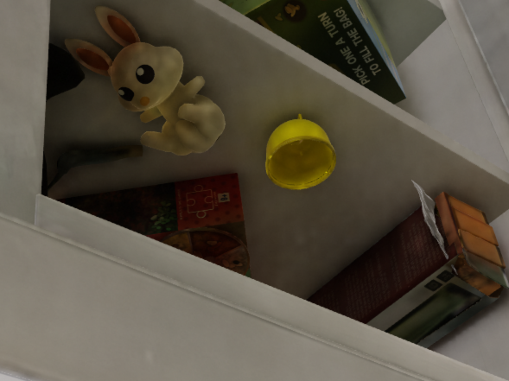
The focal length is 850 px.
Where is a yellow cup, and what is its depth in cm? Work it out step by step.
Position in the image: (289, 157)
Opposite edges: (267, 173), (328, 137)
Apparent size = √((328 − 267)² + (173 − 137)²) = 71 px
Physical size ≈ 5.7 cm
Distance = focal length × physical size / apparent size = 850 × 5.7 / 71 = 68.2 cm
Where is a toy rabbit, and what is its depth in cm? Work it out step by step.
Position in the image: (187, 117)
Opposite edges: (95, 12), (204, 151)
Apparent size = √((204 − 95)² + (151 − 12)²) = 177 px
Physical size ≈ 12.8 cm
Distance = focal length × physical size / apparent size = 850 × 12.8 / 177 = 61.5 cm
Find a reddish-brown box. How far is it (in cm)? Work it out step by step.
Position in the image: (421, 251)
Opposite edges: (377, 241), (467, 319)
Apparent size = √((467 − 377)² + (319 − 241)²) = 119 px
Physical size ≈ 11.4 cm
Distance = focal length × physical size / apparent size = 850 × 11.4 / 119 = 81.4 cm
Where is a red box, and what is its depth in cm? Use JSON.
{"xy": [136, 205], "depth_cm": 73.9}
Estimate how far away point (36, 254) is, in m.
0.305
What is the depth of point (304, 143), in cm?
72.2
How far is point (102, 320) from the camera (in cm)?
30.7
